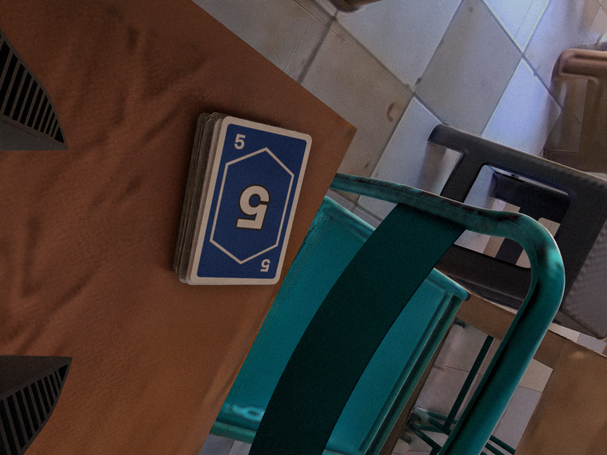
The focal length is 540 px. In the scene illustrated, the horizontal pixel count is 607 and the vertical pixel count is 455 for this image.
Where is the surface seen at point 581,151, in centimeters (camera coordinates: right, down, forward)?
(83.6, -22.7, 162.3)

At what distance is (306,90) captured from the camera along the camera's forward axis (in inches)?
11.86

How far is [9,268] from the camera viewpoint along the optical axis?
0.784 ft

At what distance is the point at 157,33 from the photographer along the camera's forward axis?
24.7 cm

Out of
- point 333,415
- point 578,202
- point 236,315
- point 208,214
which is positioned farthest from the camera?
point 578,202

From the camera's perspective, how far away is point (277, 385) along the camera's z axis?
1.639 feet

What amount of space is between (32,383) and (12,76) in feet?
0.265

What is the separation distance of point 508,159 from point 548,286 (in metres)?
0.944

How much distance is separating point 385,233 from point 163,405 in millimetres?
265

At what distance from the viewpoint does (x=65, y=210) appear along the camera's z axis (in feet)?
0.806

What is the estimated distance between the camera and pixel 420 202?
0.485 metres

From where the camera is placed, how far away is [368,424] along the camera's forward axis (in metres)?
0.865

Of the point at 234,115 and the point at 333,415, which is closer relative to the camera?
the point at 234,115

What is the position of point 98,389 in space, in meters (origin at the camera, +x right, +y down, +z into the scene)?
(-0.106, 0.084, 0.281)

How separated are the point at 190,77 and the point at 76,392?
0.168 m

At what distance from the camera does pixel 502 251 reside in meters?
1.496
